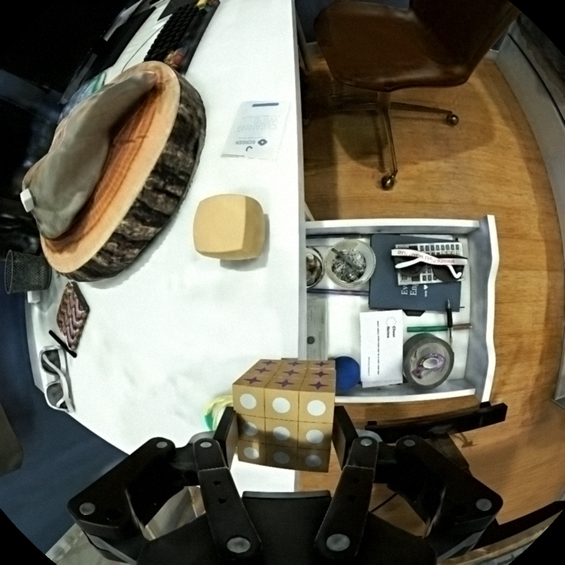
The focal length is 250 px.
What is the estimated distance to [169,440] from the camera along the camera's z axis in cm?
8.7

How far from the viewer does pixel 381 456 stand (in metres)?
0.08

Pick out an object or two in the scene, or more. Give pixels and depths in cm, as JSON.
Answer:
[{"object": "puzzle cube", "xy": [286, 422], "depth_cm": 12.0}, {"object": "light tan block", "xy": [243, 230], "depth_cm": 18.7}, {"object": "zigzag patterned case", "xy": [73, 303], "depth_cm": 30.7}, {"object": "wood slice board", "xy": [154, 146], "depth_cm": 20.3}]

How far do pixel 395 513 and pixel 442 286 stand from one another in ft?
4.39

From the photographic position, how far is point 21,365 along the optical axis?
15.31 inches

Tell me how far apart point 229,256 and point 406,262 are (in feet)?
0.98

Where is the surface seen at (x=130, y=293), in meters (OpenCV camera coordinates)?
(-0.199, 0.015, 0.285)

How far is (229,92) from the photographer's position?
0.26m

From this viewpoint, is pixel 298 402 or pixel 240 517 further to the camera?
pixel 298 402

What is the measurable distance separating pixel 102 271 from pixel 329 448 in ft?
0.97

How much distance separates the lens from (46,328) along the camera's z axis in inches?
14.58

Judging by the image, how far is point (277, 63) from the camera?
24.2 cm

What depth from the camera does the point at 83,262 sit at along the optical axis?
22.2cm

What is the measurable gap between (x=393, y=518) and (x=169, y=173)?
168.1 centimetres

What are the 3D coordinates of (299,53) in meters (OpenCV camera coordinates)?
(0.097, -1.271, 0.970)

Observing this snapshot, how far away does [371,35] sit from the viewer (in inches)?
18.07

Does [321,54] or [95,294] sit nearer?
[95,294]

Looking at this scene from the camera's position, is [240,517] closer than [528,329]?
Yes
